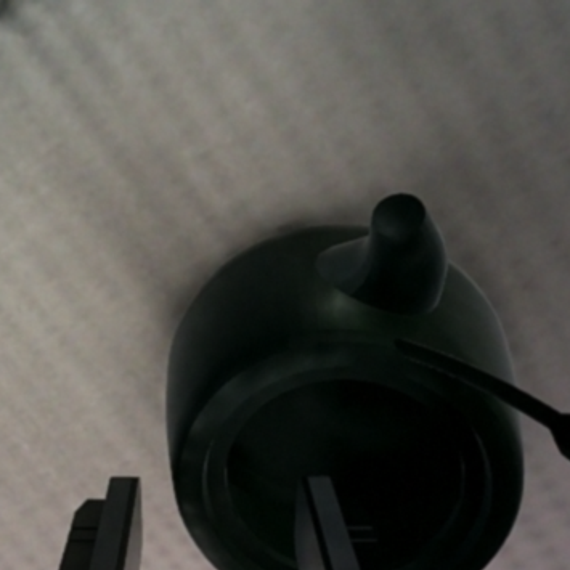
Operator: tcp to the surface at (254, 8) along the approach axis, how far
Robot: Looks like 6.4 cm.
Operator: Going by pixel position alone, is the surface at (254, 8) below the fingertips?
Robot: No.
